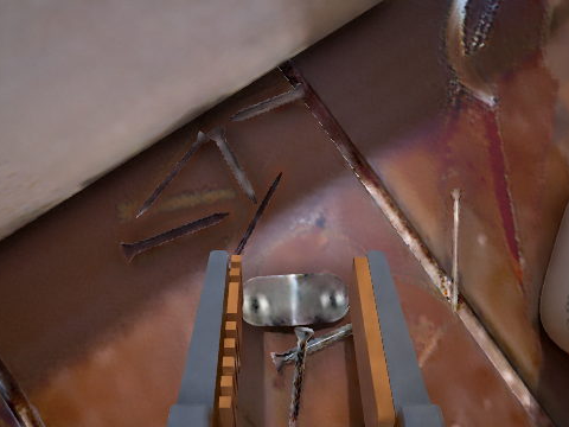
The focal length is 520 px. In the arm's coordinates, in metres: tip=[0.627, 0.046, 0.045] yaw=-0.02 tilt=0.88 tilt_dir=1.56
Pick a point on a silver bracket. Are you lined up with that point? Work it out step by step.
Silver bracket: pixel (319, 300)
Where the gripper would land, going straight down: (292, 279)
Error right in the image ≈ 0.008 m
Error up in the image ≈ -0.007 m
Image right, in the arm's axes = (cos(yaw), sin(yaw)) = (cos(-0.02), sin(-0.02)) = (1.000, -0.020)
Image up, in the arm's axes = (-sin(yaw), cos(yaw)) = (0.020, 1.000)
Move = error right · image right + error up · image up = 0.008 · (1.000, -0.020) + (-0.007) · (0.020, 1.000) = (0.008, -0.007) m
Goal = tip + move = (0.627, 0.046) + (0.008, -0.007) = (0.635, 0.039) m
Length of the move = √(0.008² + (-0.007)²) = 0.011 m
Lined up (within 0.02 m)? 0.011 < 0.02, so yes
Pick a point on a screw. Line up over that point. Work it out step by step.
Screw: pixel (328, 337)
Where the gripper would land, going straight down: (292, 279)
Error right in the image ≈ 0.010 m
Error up in the image ≈ -0.018 m
Image right, in the arm's axes = (cos(yaw), sin(yaw)) = (cos(-0.02), sin(-0.02)) = (1.000, -0.020)
Image up, in the arm's axes = (-sin(yaw), cos(yaw)) = (0.020, 1.000)
Move = error right · image right + error up · image up = 0.010 · (1.000, -0.020) + (-0.018) · (0.020, 1.000) = (0.010, -0.018) m
Goal = tip + move = (0.627, 0.046) + (0.010, -0.018) = (0.637, 0.028) m
Length of the move = √(0.010² + (-0.018)²) = 0.021 m
Lined up already (within 0.02 m)? 0.021 ≥ 0.02, so no
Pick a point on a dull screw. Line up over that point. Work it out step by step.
Dull screw: pixel (227, 152)
Where the gripper would land, going straight down: (292, 279)
Error right in the image ≈ -0.022 m
Error up in the image ≈ 0.041 m
Image right, in the arm's axes = (cos(yaw), sin(yaw)) = (cos(-0.02), sin(-0.02)) = (1.000, -0.020)
Image up, in the arm's axes = (-sin(yaw), cos(yaw)) = (0.020, 1.000)
Move = error right · image right + error up · image up = -0.022 · (1.000, -0.020) + 0.041 · (0.020, 1.000) = (-0.021, 0.041) m
Goal = tip + move = (0.627, 0.046) + (-0.021, 0.041) = (0.606, 0.087) m
Length of the move = √((-0.021)² + 0.041²) = 0.046 m
Lined up already (within 0.02 m)? 0.046 ≥ 0.02, so no
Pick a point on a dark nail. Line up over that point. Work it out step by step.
Dark nail: pixel (240, 249)
Where the gripper would land, going straight down: (292, 279)
Error right in the image ≈ -0.017 m
Error up in the image ≈ 0.009 m
Image right, in the arm's axes = (cos(yaw), sin(yaw)) = (cos(-0.02), sin(-0.02)) = (1.000, -0.020)
Image up, in the arm's axes = (-sin(yaw), cos(yaw)) = (0.020, 1.000)
Move = error right · image right + error up · image up = -0.017 · (1.000, -0.020) + 0.009 · (0.020, 1.000) = (-0.017, 0.009) m
Goal = tip + move = (0.627, 0.046) + (-0.017, 0.009) = (0.610, 0.055) m
Length of the move = √((-0.017)² + 0.009²) = 0.019 m
Lined up already (within 0.02 m)? 0.019 < 0.02, so yes
